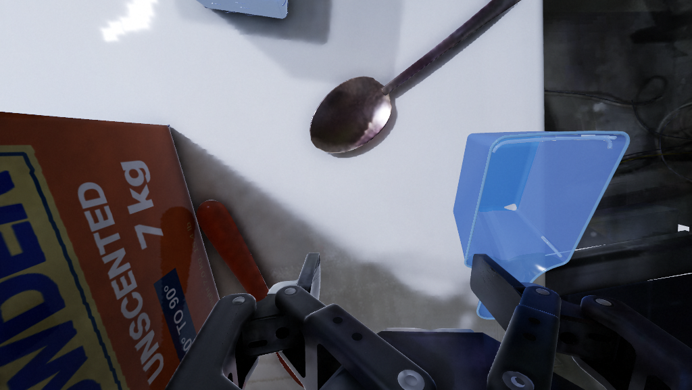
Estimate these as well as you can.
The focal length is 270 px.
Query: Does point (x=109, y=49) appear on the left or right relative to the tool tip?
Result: left
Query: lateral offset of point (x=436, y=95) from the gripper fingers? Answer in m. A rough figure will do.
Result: right 0.03
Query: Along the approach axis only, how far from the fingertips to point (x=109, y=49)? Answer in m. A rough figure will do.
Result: 0.03
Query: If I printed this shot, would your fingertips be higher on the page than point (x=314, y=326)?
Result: yes
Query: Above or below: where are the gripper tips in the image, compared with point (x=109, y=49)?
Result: below
